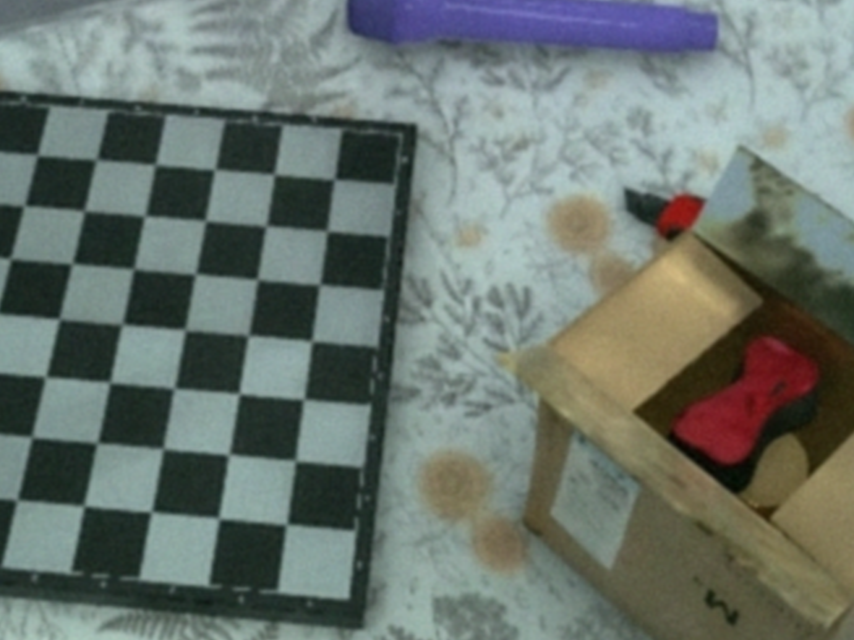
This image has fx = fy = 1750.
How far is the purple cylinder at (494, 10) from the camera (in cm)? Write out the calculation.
Actual span ≈ 23.6 cm
Endpoints: (345, 6), (717, 16)
Span in the image = √((717 - 345)² + (16 - 6)²) = 372 px
Distance from the camera = focal length × actual span / span in the image = 1750 × 23.6 / 372 = 111.0 cm
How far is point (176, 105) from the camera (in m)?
1.075
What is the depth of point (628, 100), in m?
1.104
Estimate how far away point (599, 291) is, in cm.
102.5
